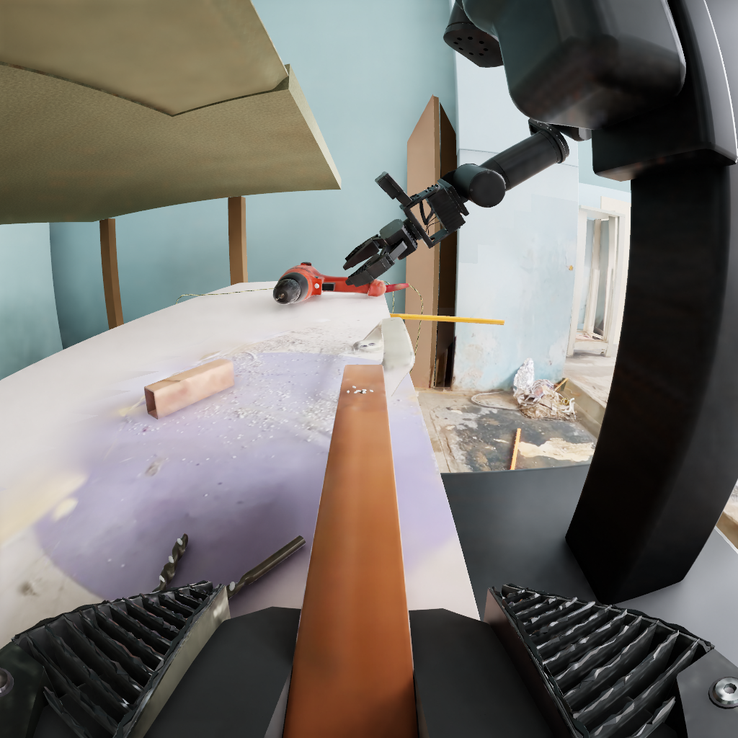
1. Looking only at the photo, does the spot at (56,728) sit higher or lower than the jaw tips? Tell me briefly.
In the photo, the spot at (56,728) appears lower than the jaw tips.
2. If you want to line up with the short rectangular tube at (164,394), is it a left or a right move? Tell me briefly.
Left for the short rectangular tube at (164,394).
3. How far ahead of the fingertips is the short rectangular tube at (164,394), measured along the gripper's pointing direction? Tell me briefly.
Around 0.151 m to go.
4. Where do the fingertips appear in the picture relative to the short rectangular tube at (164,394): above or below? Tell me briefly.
The fingertips appear below the short rectangular tube at (164,394) in the picture.
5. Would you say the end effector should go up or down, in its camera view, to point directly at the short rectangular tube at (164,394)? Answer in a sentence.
Head up to aim at the short rectangular tube at (164,394).
